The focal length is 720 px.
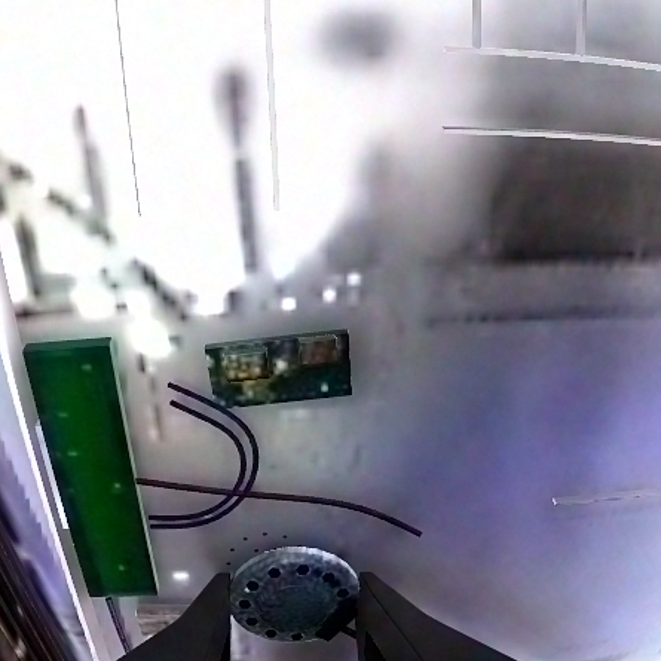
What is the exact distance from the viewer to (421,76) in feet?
0.380

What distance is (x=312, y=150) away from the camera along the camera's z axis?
0.120 meters

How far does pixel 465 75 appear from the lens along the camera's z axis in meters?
0.116

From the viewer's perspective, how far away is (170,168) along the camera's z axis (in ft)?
0.388

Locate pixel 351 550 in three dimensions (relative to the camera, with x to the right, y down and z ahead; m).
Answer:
(0.005, 0.051, 0.162)

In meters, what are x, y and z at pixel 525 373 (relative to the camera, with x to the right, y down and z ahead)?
(0.040, 0.008, 0.145)

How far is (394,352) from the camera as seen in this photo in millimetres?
139

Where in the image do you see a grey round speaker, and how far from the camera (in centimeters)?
[266,588], 14.9 centimeters

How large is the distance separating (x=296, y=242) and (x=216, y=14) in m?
0.042

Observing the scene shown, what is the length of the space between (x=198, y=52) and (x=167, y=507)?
95 mm

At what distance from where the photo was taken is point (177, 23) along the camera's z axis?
107 mm

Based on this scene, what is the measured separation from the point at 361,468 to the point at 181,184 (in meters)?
0.070

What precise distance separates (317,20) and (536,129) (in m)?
0.042

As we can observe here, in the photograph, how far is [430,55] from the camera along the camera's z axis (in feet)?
0.375

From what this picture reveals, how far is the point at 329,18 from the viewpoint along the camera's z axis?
110 millimetres
